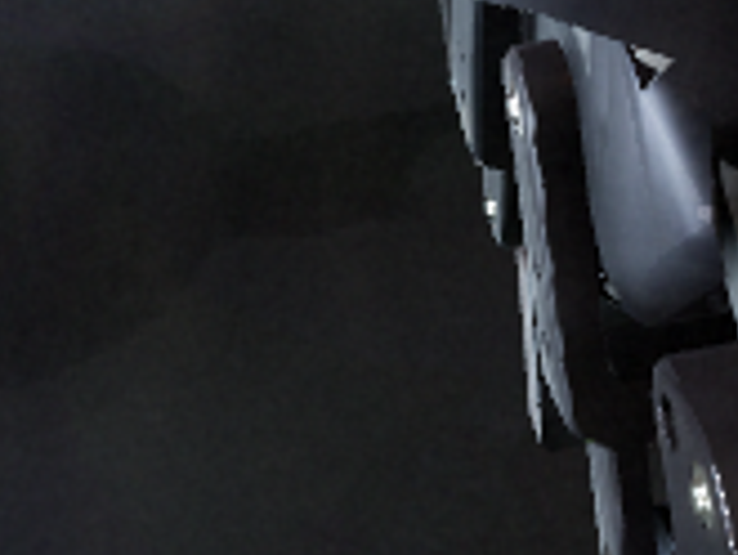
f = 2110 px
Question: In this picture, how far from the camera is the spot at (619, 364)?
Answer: Estimated at 8.7 in.

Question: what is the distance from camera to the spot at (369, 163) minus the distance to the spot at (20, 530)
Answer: It's 2.5 in deeper.

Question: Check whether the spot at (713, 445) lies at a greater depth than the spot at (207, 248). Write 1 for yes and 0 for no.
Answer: 0

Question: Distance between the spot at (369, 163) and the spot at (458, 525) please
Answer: Close to 4.2 in.

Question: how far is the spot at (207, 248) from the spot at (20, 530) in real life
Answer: Straight line: 3.3 in.

